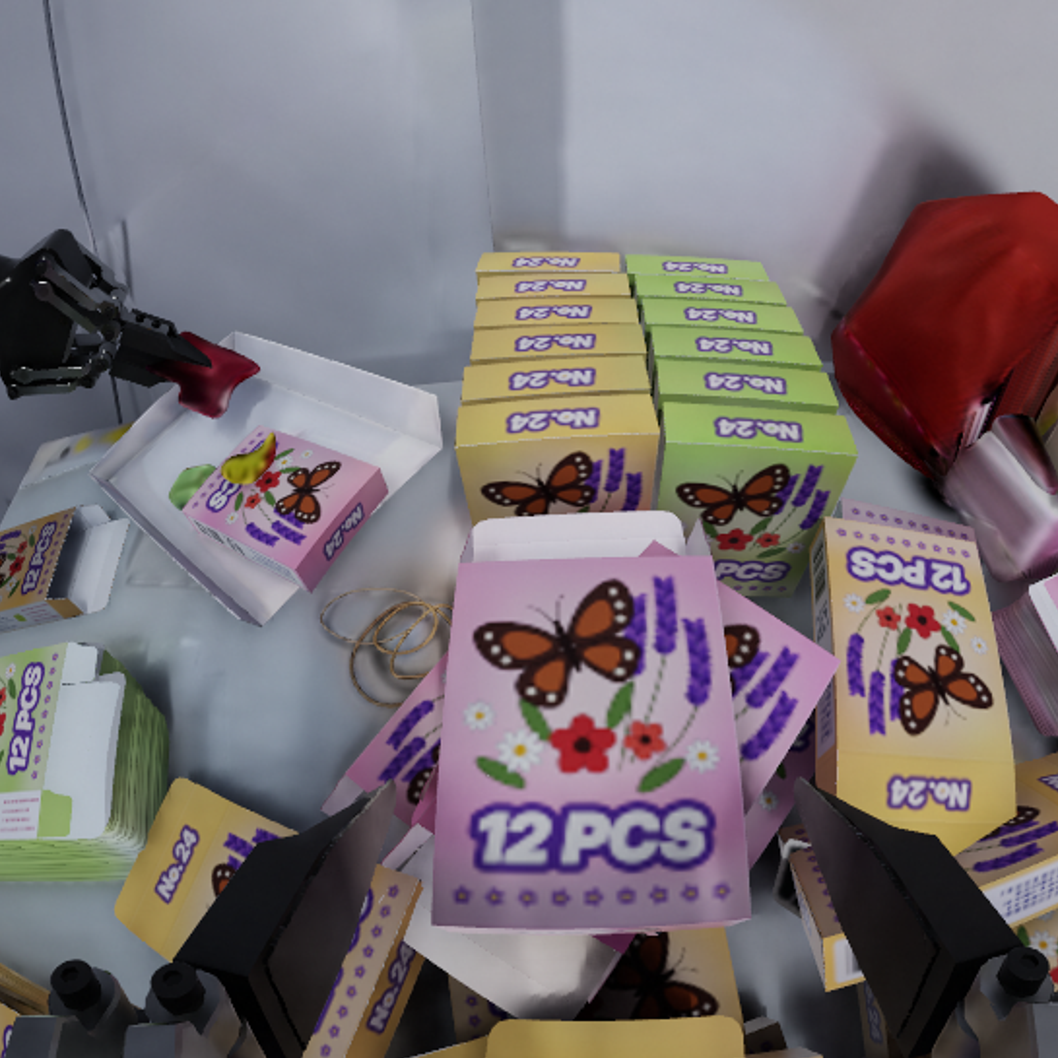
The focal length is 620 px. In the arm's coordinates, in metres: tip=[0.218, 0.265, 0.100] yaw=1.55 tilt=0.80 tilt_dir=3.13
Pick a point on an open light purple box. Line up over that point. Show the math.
Open light purple box: pixel (631, 713)
Spot straight below the gripper: (596, 798)
Gap right in the picture ≈ 0.009 m
Gap up in the picture ≈ 0.019 m
Picture right, in the arm's axes = (cos(yaw), sin(yaw)) = (cos(1.55), sin(1.55)) = (0.021, 1.000)
Picture up, in the arm's axes = (-sin(yaw), cos(yaw)) = (-1.000, 0.021)
Move = gap right * picture right + gap up * picture up = 0.009 * (0.021, 1.000) + 0.019 * (-1.000, 0.021) = (-0.019, 0.009) m
Goal = tip + move = (0.218, 0.265) + (-0.019, 0.009) = (0.199, 0.274) m
Length of the move = sqrt((-0.019)^2 + 0.009^2) = 0.021 m
Lined up before the move (within 0.02 m)? 0.021 >= 0.02, so no
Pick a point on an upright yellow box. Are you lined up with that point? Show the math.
Upright yellow box: pixel (521, 288)
Spot straight below the gripper: (596, 798)
Gap right in the picture ≈ -0.028 m
Gap up in the picture ≈ 0.209 m
Picture right, in the arm's axes = (cos(yaw), sin(yaw)) = (cos(1.55), sin(1.55)) = (0.021, 1.000)
Picture up, in the arm's axes = (-sin(yaw), cos(yaw)) = (-1.000, 0.021)
Move = gap right * picture right + gap up * picture up = -0.028 * (0.021, 1.000) + 0.209 * (-1.000, 0.021) = (-0.210, -0.024) m
Goal = tip + move = (0.218, 0.265) + (-0.210, -0.024) = (0.008, 0.241) m
Length of the move = sqrt((-0.210)^2 + (-0.024)^2) = 0.211 m
Lined up (within 0.02 m)? 0.211 >= 0.02, so no
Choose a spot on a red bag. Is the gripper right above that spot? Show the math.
Red bag: pixel (925, 369)
Spot straight below the gripper: (596, 798)
Gap right in the picture ≈ 0.164 m
Gap up in the picture ≈ 0.199 m
Picture right, in the arm's axes = (cos(yaw), sin(yaw)) = (cos(1.55), sin(1.55)) = (0.021, 1.000)
Picture up, in the arm's axes = (-sin(yaw), cos(yaw)) = (-1.000, 0.021)
Move = gap right * picture right + gap up * picture up = 0.164 * (0.021, 1.000) + 0.199 * (-1.000, 0.021) = (-0.196, 0.168) m
Goal = tip + move = (0.218, 0.265) + (-0.196, 0.168) = (0.022, 0.433) m
Length of the move = sqrt((-0.196)^2 + 0.168^2) = 0.258 m
Lined up (within 0.02 m)? 0.258 >= 0.02, so no
